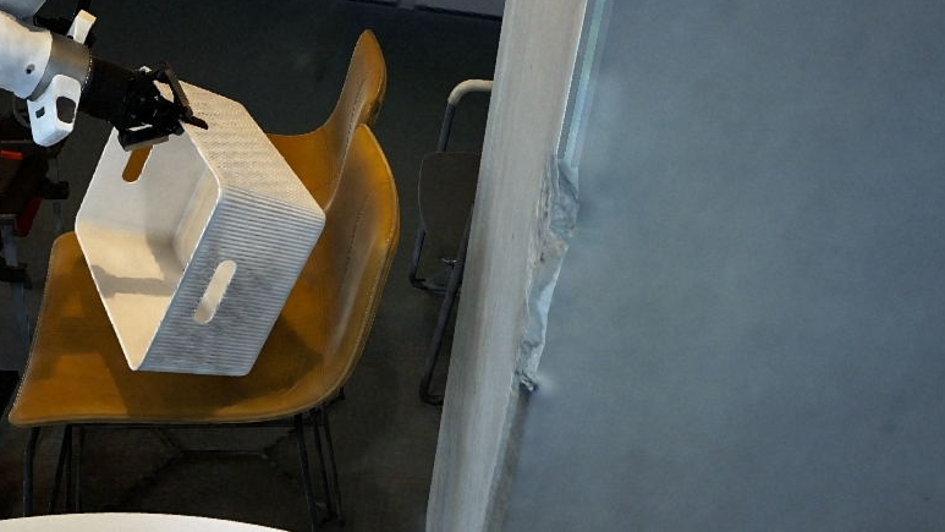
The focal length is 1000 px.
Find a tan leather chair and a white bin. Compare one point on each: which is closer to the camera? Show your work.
Tan leather chair: at (360, 250), depth ≈ 143.3 cm
White bin: at (163, 242), depth ≈ 162.0 cm
Comparison: 143.3 < 162.0
Answer: tan leather chair
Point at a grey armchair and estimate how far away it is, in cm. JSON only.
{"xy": [450, 229], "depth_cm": 237.8}
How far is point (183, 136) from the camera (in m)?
1.549
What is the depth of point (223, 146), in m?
1.332
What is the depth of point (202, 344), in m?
1.320
